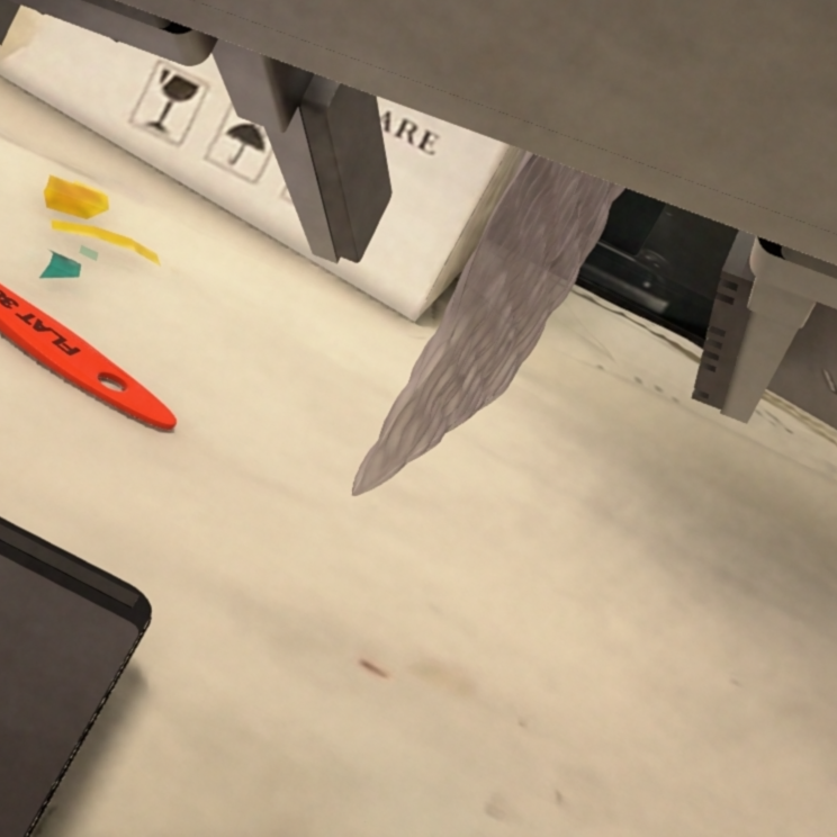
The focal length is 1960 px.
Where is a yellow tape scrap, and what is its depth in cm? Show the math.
Pixel: (72, 203)
Edge pixels: (43, 189), (109, 208)
Size in the image = √((109 - 43)² + (208 - 189)²) = 69 px
Real size ≈ 2.2 cm
Distance from the camera = focal length · real size / size in the image = 1960 · 2.2 / 69 = 62.5 cm
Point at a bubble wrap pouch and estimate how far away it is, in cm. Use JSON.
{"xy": [457, 374], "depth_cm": 35.4}
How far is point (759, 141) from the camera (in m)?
0.14
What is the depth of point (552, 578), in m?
0.57
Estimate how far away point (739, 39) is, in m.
0.13
